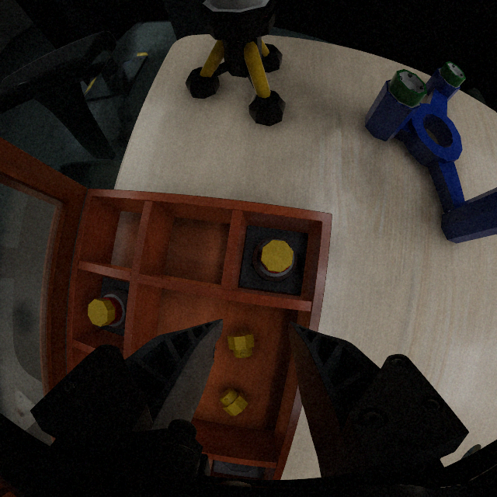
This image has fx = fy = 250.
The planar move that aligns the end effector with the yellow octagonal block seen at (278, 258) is 1.3 centimeters right and 2.3 centimeters up.
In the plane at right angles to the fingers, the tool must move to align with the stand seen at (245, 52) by 1.2 centimeters left and 19.4 centimeters up.
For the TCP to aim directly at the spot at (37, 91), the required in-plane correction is 28.9 centimeters left and 22.8 centimeters up.
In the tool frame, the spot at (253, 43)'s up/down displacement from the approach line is 20.0 centimeters up.
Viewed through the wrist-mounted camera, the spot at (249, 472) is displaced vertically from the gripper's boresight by 18.4 centimeters down.
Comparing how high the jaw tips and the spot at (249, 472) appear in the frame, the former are higher.
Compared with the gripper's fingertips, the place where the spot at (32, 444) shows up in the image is lower.
